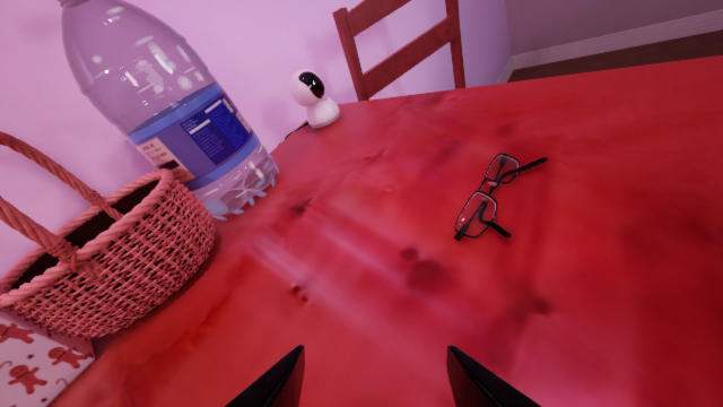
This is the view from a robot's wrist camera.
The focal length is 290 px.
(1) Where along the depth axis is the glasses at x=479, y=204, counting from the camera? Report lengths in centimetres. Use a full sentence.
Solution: Looking through the camera, the glasses at x=479, y=204 is about 27.6 centimetres away.
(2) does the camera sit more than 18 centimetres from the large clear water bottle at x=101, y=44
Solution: yep
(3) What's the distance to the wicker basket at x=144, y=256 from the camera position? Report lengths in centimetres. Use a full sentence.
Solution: From the lens, the wicker basket at x=144, y=256 is about 35.9 centimetres away.
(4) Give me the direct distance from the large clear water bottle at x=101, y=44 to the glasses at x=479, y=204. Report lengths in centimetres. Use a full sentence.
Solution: In the real scene, the large clear water bottle at x=101, y=44 and the glasses at x=479, y=204 are separated by 47.8 centimetres, point to point.
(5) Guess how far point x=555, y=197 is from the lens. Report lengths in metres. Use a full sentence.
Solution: In this image, the depth of point x=555, y=197 is roughly 0.262 metres.
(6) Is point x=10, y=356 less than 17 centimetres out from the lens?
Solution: nope
